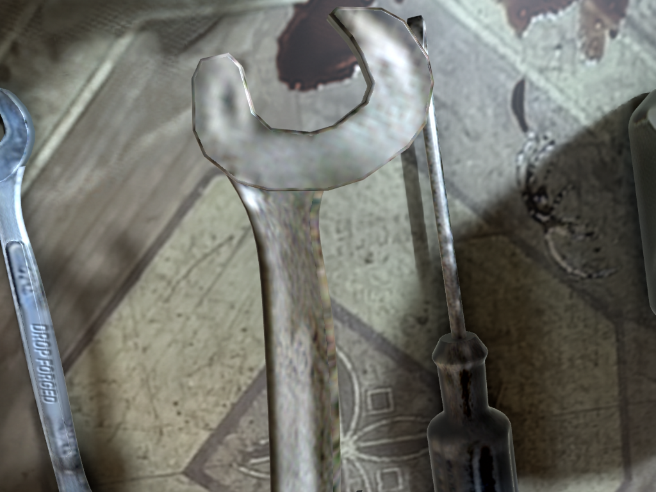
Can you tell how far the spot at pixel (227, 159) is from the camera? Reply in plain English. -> From the lens, the spot at pixel (227, 159) is about 0.085 metres away.
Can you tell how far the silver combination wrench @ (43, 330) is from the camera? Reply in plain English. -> From the lens, the silver combination wrench @ (43, 330) is about 0.233 metres away.
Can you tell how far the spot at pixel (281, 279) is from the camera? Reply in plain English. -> From the lens, the spot at pixel (281, 279) is about 0.088 metres away.
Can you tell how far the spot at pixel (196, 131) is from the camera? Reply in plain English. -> From the lens, the spot at pixel (196, 131) is about 0.084 metres away.
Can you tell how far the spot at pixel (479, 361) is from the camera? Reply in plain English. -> From the lens, the spot at pixel (479, 361) is about 0.227 metres away.
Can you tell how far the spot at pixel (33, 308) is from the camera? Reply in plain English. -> From the lens, the spot at pixel (33, 308) is about 0.231 metres away.
